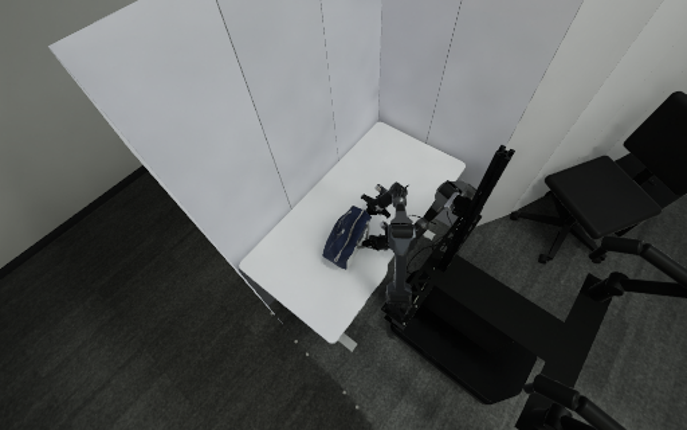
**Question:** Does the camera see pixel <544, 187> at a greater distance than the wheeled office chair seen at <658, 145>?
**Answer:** yep

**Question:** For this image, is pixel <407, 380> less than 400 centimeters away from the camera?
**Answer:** yep

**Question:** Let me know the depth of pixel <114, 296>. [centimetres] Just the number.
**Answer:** 229

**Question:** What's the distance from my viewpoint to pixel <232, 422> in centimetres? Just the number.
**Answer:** 187

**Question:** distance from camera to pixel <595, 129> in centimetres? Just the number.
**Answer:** 192

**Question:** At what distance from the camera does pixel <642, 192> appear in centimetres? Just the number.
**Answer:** 195

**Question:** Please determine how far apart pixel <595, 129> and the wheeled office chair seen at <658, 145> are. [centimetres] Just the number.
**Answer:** 30

